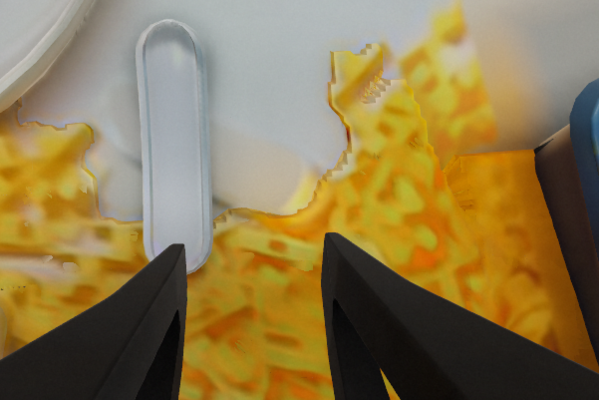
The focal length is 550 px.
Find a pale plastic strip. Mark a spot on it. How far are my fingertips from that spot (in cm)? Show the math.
Where the fingertips would meet: at (254, 262), depth ≈ 12.1 cm
Pale plastic strip: at (185, 162), depth ≈ 16.3 cm
Ahead = object depth − fingertip depth = 16.3 − 12.1 = 4.2 cm
Right of the fingertips ≈ -1.9 cm
Down from the fingertips ≈ -2.2 cm
Total distance = √(ahead² + right² + down²) = √(4.2² + (-1.9)² + (-2.2)²) = 5.1 cm
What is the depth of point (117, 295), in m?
0.085
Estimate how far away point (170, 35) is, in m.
0.157
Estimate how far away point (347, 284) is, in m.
0.093
